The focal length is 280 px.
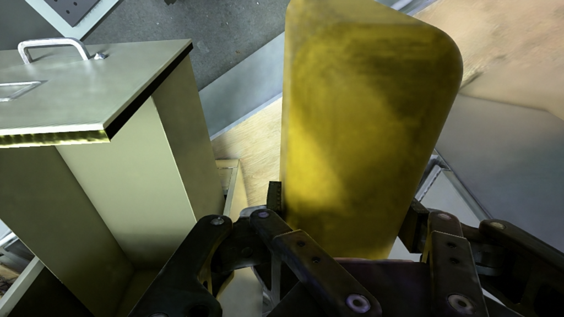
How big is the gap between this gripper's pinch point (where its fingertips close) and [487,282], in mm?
83

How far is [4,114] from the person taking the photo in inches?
10.33

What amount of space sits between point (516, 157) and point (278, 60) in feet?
2.53

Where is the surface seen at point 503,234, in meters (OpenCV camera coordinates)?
(0.085, 0.029, 0.107)

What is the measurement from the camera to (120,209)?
0.70 m

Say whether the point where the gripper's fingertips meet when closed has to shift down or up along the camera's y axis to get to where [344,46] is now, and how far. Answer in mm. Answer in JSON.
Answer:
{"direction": "up", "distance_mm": 56}

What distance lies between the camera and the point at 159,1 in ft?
4.37

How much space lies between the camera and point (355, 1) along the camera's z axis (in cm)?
13.7

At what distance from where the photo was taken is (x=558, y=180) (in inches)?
16.27

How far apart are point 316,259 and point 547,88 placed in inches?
35.03

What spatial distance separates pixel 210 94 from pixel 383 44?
1272mm

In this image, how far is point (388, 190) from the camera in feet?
0.36

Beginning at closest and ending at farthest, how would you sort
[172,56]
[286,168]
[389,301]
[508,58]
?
[389,301]
[286,168]
[172,56]
[508,58]

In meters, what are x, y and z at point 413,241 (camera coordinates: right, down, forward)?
(0.062, 0.039, 0.130)

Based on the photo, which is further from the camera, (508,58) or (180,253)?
(508,58)

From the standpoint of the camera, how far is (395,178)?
10.7 centimetres

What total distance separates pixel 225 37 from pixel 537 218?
1.43 meters

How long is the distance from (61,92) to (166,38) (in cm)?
129.9

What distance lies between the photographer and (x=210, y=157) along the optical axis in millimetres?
582

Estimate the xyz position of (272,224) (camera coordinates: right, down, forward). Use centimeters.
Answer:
(-0.4, 2.6, 11.0)

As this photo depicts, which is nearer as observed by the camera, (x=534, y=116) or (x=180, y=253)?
(x=180, y=253)

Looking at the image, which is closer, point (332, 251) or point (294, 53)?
point (294, 53)

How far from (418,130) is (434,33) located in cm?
3.1

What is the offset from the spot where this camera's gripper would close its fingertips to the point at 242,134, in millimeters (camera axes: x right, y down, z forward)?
(-135, -87, 571)

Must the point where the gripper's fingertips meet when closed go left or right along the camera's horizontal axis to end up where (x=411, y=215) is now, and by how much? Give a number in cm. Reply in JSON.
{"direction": "right", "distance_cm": 3.1}

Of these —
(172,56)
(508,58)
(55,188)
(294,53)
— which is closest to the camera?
(294,53)

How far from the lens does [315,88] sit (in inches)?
3.51
